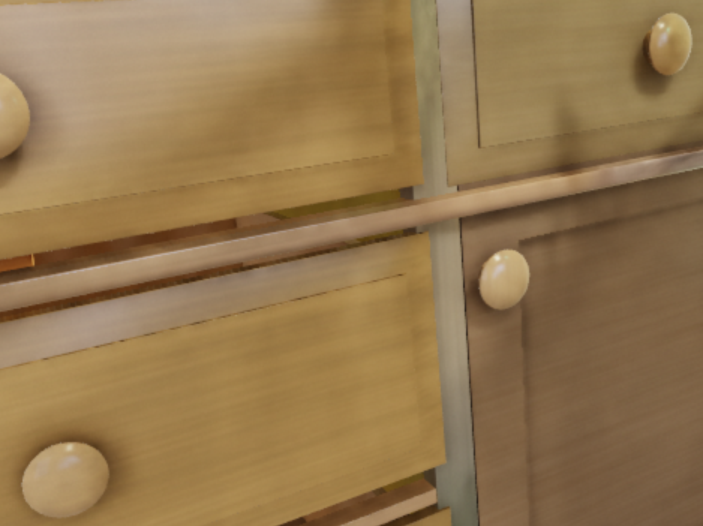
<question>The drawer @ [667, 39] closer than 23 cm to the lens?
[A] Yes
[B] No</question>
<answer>B</answer>
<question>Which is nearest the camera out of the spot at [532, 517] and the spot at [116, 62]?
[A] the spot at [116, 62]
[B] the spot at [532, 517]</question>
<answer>A</answer>
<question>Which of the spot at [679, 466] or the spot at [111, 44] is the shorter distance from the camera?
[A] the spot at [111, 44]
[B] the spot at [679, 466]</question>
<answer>A</answer>
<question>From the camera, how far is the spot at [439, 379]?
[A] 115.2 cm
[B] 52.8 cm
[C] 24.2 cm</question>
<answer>B</answer>
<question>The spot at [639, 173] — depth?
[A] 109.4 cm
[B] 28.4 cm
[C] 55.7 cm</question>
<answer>C</answer>
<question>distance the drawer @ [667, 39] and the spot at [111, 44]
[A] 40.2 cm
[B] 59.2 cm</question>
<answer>A</answer>
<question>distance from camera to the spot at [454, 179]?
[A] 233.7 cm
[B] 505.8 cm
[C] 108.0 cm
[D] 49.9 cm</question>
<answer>D</answer>
